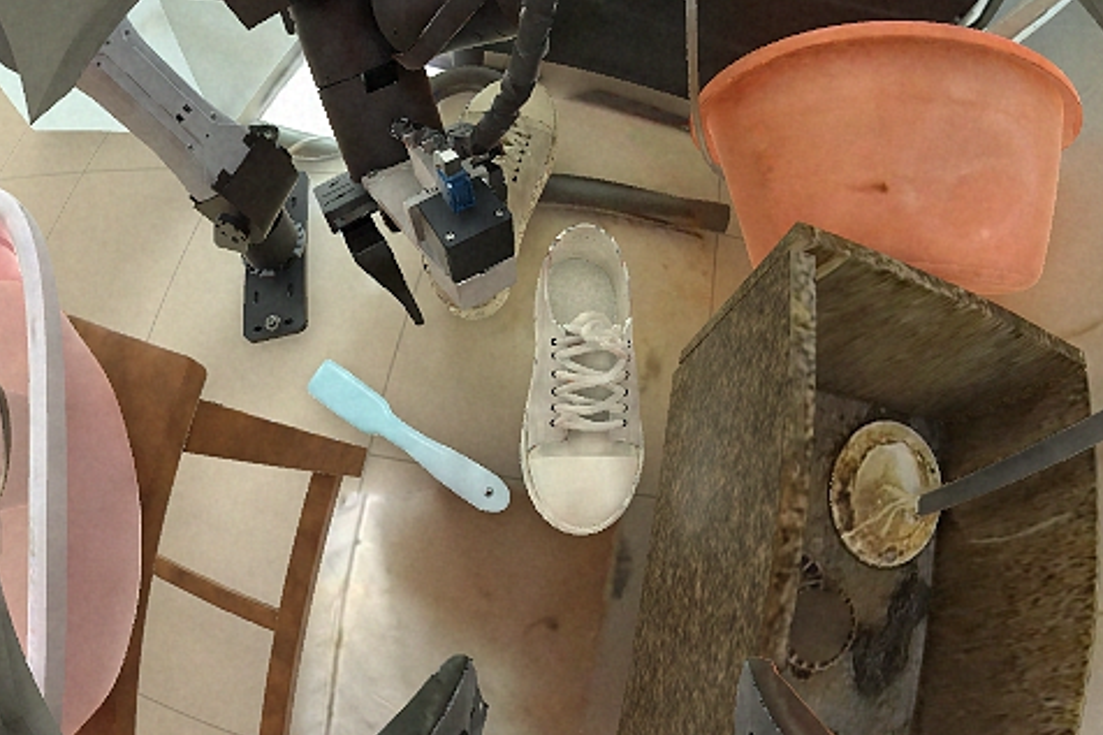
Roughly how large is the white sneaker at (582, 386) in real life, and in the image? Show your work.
Real size ≈ 25.9 cm
Opposite edges: (582, 225), (582, 532)
Size in the image = 532 - 225 = 307 px
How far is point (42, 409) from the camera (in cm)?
8.7
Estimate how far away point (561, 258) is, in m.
0.480
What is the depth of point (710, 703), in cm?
25.5
